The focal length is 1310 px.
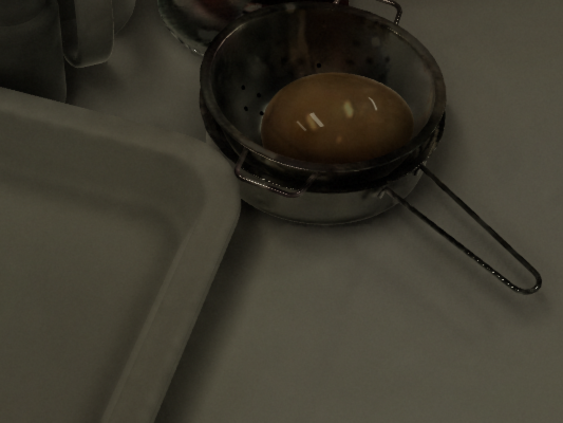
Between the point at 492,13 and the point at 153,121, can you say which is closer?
the point at 153,121

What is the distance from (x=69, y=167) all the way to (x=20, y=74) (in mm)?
43

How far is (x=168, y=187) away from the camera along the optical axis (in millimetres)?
510

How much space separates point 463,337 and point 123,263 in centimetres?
13.3

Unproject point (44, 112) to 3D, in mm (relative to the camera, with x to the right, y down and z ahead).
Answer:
(-93, -39, 513)

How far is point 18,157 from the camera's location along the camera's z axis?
1.710ft

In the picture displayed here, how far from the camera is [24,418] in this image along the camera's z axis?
0.454 metres

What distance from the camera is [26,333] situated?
18.79 inches

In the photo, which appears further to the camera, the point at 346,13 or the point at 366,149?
the point at 346,13

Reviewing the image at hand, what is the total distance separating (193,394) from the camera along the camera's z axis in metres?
0.473

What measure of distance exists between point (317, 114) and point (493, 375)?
0.392 feet

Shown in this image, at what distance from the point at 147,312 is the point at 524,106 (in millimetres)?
207

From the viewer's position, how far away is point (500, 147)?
56.9 cm

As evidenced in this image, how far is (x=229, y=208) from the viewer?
19.22 inches

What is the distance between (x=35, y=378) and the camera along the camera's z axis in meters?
0.465

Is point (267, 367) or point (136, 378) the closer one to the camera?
point (136, 378)

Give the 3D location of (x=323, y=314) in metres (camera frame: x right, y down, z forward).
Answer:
(0.016, 0.039, 0.502)
